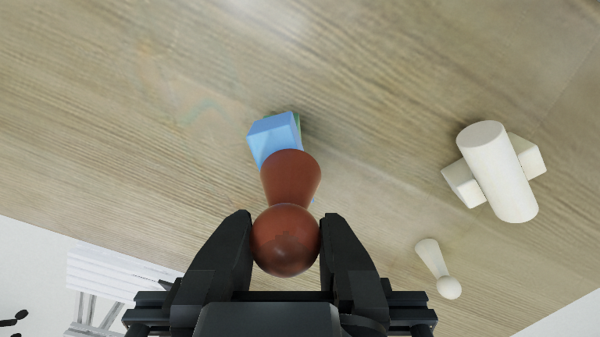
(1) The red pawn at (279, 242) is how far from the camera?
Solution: approx. 9.6 cm
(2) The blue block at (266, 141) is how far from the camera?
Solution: approx. 15.2 cm
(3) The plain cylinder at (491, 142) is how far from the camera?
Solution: approx. 16.6 cm
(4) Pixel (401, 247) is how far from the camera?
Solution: approx. 27.9 cm
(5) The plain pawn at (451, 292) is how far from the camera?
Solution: approx. 22.4 cm
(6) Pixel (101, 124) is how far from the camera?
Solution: approx. 21.0 cm
